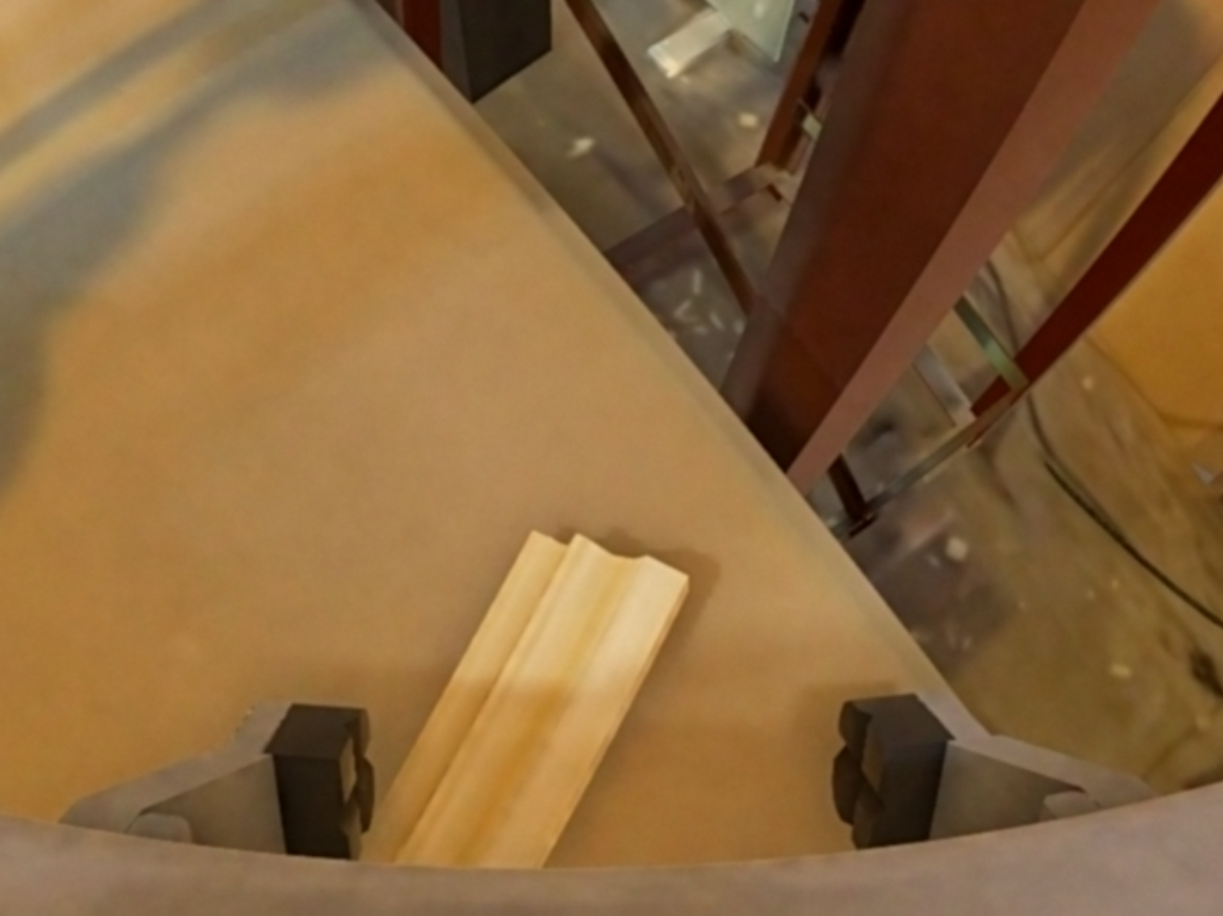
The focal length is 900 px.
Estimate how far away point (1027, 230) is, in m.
1.04
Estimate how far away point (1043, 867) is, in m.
0.06
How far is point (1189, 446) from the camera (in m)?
0.93
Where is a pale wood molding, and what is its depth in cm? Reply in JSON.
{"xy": [515, 802], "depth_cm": 11.0}
